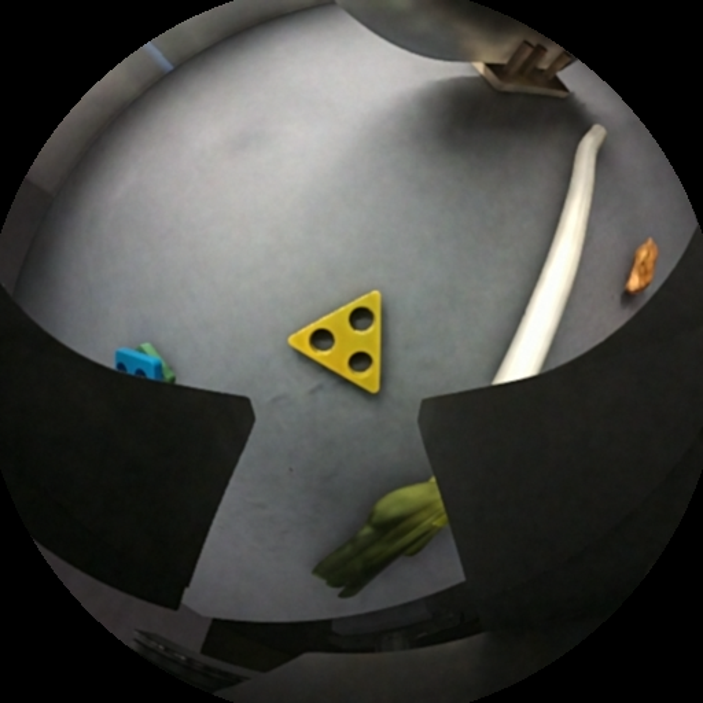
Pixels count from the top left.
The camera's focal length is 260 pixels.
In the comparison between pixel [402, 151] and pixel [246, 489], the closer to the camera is pixel [402, 151].
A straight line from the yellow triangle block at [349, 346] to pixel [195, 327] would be 9.0 centimetres long.
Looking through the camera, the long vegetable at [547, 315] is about 10.8 centimetres away.
